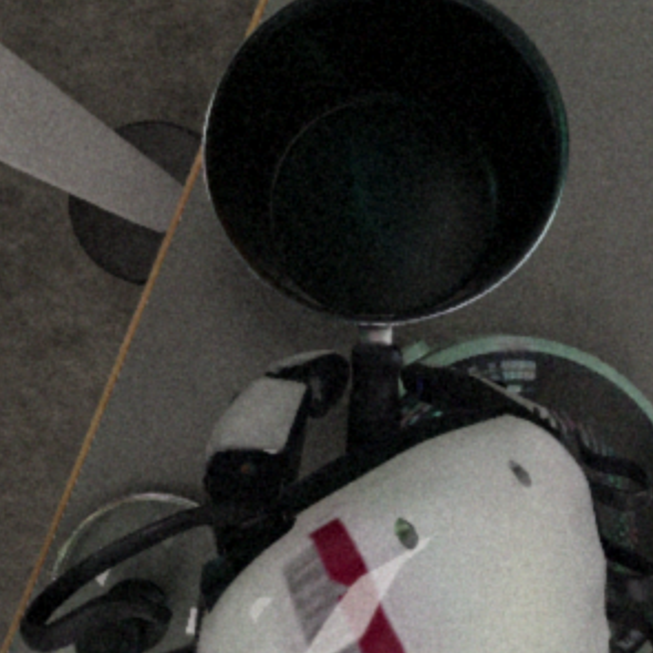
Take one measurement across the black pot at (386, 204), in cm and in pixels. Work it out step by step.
Physical size ≈ 19.0 cm
Opposite edges: (248, 268), (559, 92)
Apparent size = √((559 - 248)² + (268 - 92)²) = 357 px
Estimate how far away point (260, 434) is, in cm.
10.5
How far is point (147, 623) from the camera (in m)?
0.284
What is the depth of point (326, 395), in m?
0.160
